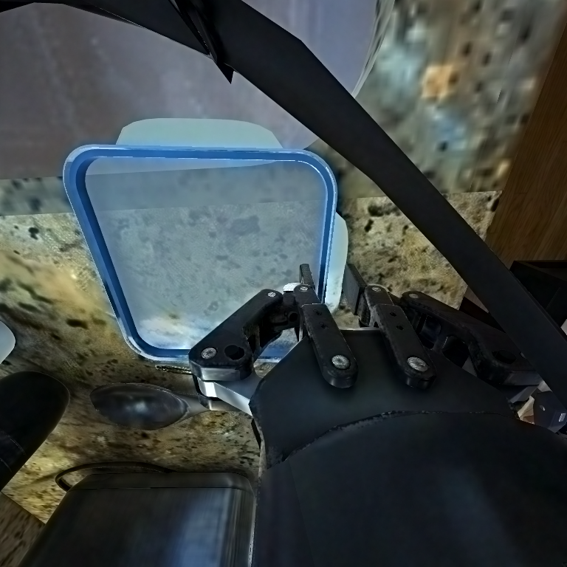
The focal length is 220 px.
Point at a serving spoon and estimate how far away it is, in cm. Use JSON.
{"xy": [172, 410], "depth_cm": 23.9}
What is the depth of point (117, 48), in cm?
29.1
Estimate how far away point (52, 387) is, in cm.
22.5
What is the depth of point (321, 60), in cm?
26.0
